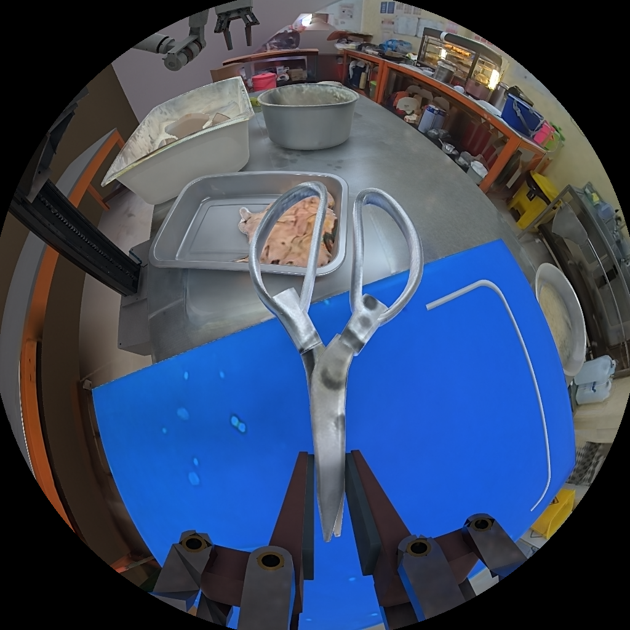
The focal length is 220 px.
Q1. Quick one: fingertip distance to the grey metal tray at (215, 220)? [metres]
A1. 0.406 m

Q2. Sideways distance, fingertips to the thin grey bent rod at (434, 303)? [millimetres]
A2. 112 mm to the right

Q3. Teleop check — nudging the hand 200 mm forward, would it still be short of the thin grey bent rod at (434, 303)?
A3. No

